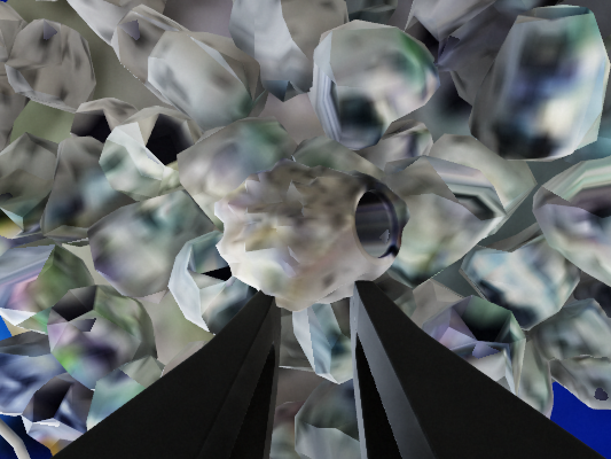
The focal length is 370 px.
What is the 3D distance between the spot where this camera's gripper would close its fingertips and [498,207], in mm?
57

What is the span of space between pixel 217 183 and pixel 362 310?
6.7 centimetres

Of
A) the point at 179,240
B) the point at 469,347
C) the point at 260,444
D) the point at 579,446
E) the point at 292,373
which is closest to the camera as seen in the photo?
the point at 579,446

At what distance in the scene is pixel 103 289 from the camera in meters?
0.143

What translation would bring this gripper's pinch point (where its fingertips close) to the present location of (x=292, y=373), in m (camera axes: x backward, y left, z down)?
(-0.083, 0.009, 0.052)

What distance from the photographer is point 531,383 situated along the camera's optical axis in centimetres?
13.0

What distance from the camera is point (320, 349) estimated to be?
0.117 m

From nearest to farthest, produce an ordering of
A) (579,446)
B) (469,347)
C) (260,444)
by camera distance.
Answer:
1. (579,446)
2. (260,444)
3. (469,347)

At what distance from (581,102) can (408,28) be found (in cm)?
5.7

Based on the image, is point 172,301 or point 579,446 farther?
point 172,301

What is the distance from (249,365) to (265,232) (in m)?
0.030

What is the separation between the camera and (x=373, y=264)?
77mm

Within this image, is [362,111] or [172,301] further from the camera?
[172,301]

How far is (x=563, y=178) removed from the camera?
0.114m

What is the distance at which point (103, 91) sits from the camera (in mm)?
207

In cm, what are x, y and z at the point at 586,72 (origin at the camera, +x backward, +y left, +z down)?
(-9.4, -7.3, -4.0)

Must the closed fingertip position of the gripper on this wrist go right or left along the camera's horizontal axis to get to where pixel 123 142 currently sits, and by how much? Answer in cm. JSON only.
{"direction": "left", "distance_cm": 6.7}

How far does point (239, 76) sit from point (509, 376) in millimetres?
122

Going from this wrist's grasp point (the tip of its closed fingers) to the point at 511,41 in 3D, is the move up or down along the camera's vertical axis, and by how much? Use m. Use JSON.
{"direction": "up", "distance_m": 0.068}

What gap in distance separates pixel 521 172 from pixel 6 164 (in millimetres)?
197

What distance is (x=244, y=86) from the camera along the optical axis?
0.398 feet

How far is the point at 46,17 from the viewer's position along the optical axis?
0.216 meters

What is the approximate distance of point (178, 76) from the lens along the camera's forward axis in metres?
0.123

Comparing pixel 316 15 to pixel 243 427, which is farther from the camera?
pixel 316 15

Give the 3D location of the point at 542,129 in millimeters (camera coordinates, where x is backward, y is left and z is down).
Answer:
(-102, -66, -28)

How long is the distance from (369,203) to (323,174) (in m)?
0.014

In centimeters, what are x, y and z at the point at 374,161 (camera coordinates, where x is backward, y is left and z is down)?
(-13.9, -2.6, -2.5)
